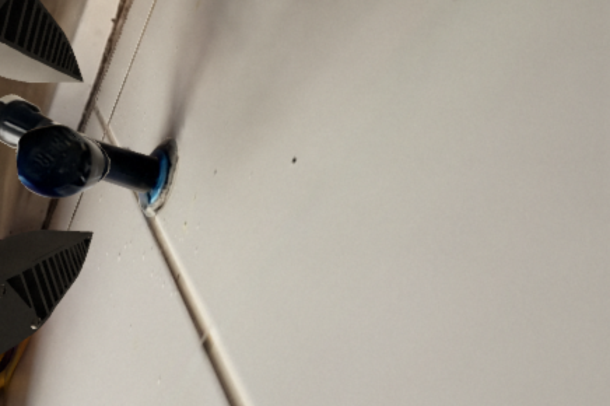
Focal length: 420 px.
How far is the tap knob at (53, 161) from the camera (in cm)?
16.7
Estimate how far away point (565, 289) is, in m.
0.070
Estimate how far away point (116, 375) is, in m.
0.216
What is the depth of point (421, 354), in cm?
8.8
